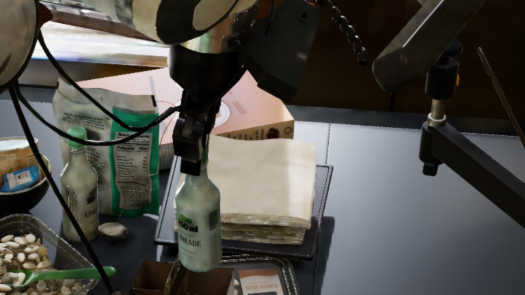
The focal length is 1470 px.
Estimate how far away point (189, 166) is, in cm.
153.0
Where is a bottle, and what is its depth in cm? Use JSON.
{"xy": [201, 218], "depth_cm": 156.9}
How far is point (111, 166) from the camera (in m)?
1.97
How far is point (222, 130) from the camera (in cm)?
213.6
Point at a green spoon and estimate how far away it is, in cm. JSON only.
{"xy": [33, 277], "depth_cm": 182.7}
